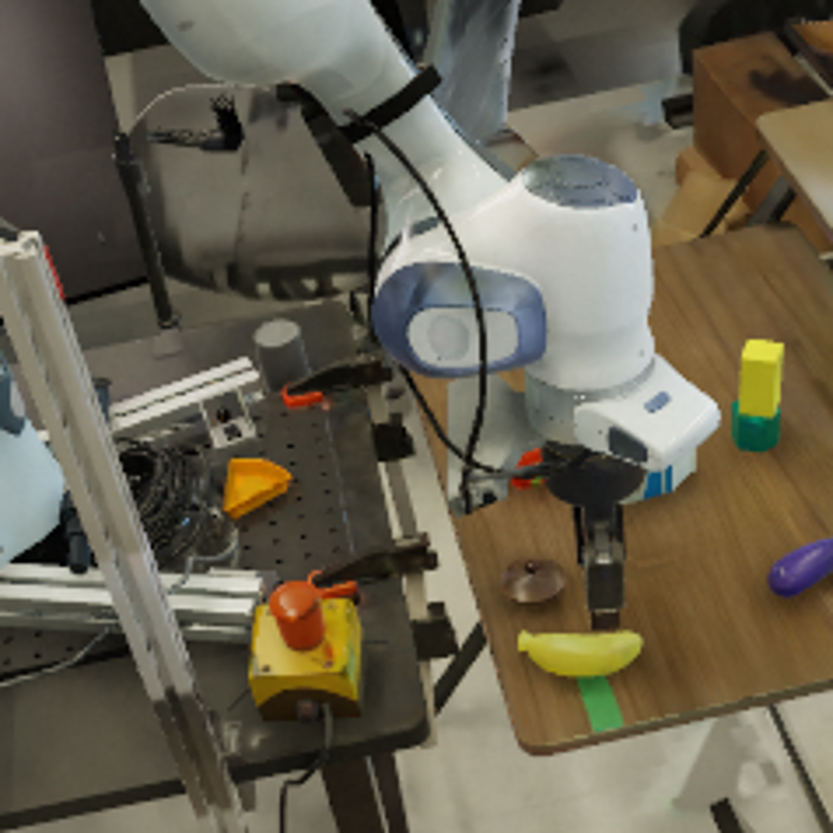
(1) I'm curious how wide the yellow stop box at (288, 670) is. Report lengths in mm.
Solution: About 89 millimeters
